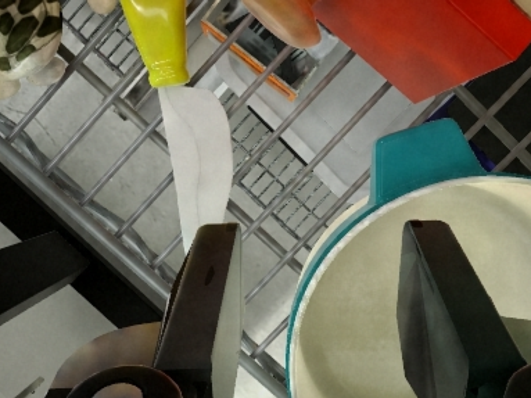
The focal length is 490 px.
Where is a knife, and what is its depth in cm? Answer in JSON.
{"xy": [197, 126], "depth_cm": 20.0}
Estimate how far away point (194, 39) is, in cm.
73.2
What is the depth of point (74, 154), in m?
0.923
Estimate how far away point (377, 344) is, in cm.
21.5
